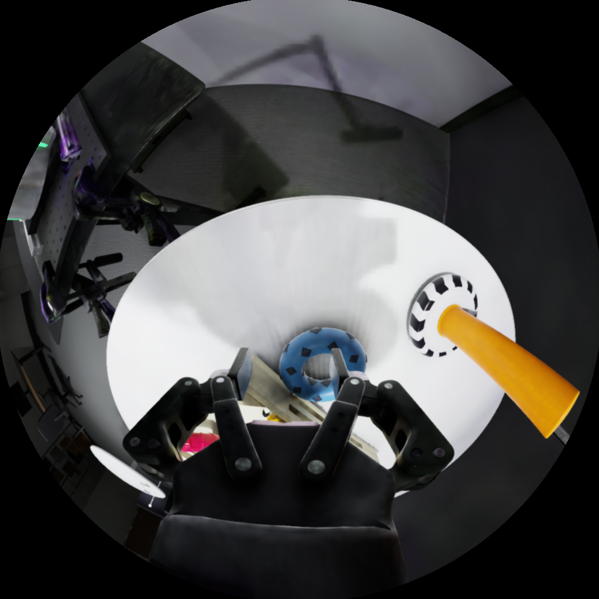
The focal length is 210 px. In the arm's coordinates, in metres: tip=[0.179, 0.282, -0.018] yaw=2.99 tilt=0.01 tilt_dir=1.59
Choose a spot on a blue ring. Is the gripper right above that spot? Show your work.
Blue ring: pixel (292, 360)
Spot straight below the gripper: (292, 320)
Error right in the picture: about 0.001 m
Error up in the picture: about -0.031 m
Picture right, in the arm's axes = (cos(yaw), sin(yaw)) = (cos(2.99), sin(2.99)) = (-0.989, 0.151)
Picture up, in the arm's axes = (-sin(yaw), cos(yaw)) = (-0.151, -0.989)
Move = error right * picture right + error up * picture up = 0.001 * (-0.989, 0.151) + (-0.031) * (-0.151, -0.989) = (0.004, 0.031) m
New position = tip + move = (0.179, 0.282) + (0.004, 0.031) = (0.183, 0.313) m
Length of the move = sqrt(0.004^2 + 0.031^2) = 0.031 m
Lined up (within 0.02 m)? 0.031 >= 0.02, so no
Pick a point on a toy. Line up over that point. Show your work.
Toy: pixel (437, 331)
Spot straight below the gripper: (292, 320)
Error right in the picture: about 0.162 m
Error up in the picture: about -0.008 m
Picture right, in the arm's axes = (cos(yaw), sin(yaw)) = (cos(2.99), sin(2.99)) = (-0.989, 0.151)
Picture up, in the arm's axes = (-sin(yaw), cos(yaw)) = (-0.151, -0.989)
Move = error right * picture right + error up * picture up = 0.162 * (-0.989, 0.151) + (-0.008) * (-0.151, -0.989) = (-0.159, 0.032) m
New position = tip + move = (0.179, 0.282) + (-0.159, 0.032) = (0.020, 0.314) m
Length of the move = sqrt((-0.159)^2 + 0.032^2) = 0.162 m
Lined up already (within 0.02 m)? 0.162 >= 0.02, so no
